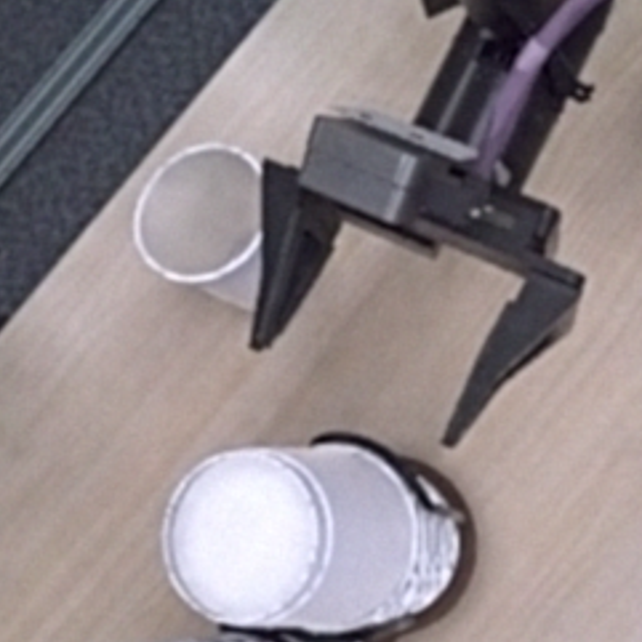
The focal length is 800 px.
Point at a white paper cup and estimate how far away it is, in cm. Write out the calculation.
Pixel: (267, 507)
Opposite edges: (290, 447), (290, 626)
Size in the image = 626 - 447 = 179 px
Real size ≈ 6.4 cm
Distance = focal length * real size / size in the image = 800 * 6.4 / 179 = 28.6 cm
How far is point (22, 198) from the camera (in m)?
1.595
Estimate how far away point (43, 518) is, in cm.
58.3
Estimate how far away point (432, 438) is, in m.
0.520
